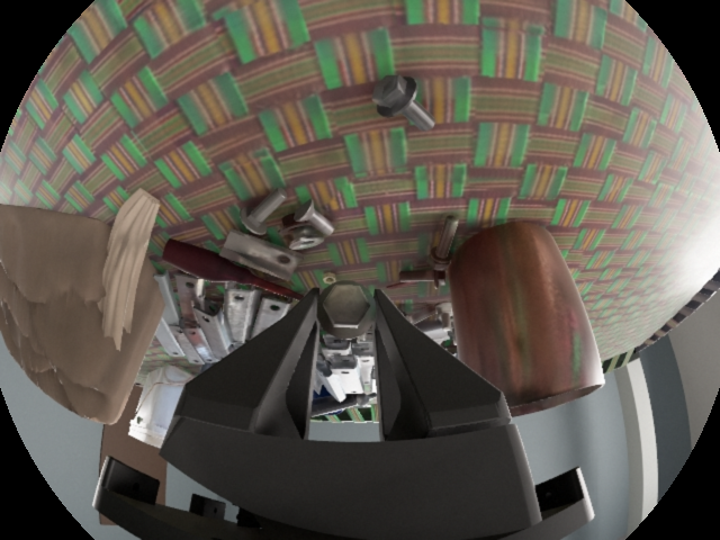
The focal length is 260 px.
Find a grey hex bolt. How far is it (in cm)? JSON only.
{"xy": [354, 317], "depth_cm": 9.6}
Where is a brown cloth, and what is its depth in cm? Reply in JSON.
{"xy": [72, 275], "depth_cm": 12.6}
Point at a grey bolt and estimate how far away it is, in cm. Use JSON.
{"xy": [325, 226], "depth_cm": 18.5}
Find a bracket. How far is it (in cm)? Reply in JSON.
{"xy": [351, 374], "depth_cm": 29.9}
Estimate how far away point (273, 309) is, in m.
0.269
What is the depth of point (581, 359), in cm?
10.6
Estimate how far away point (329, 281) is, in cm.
24.7
